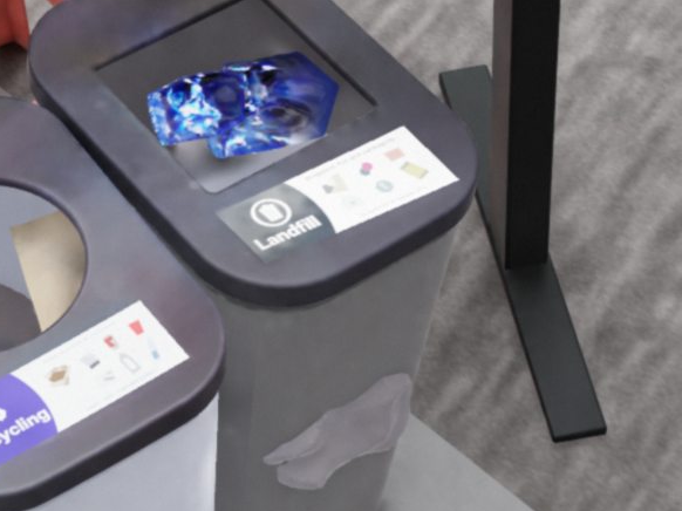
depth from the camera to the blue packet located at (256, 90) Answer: 2.55 meters
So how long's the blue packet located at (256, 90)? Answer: 0.18 meters
